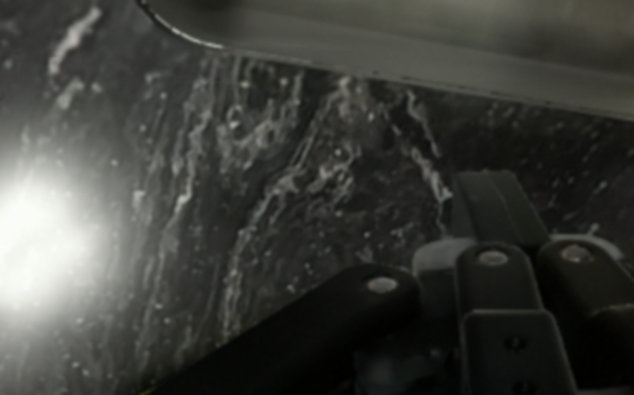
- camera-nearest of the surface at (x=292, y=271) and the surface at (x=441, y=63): the surface at (x=292, y=271)
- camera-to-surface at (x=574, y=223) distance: 0.242 m
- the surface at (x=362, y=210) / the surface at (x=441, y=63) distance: 0.078 m
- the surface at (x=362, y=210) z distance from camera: 0.234 m
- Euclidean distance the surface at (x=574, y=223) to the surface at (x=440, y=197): 0.045 m
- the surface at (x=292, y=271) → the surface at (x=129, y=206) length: 0.050 m
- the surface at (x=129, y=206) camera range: 0.228 m
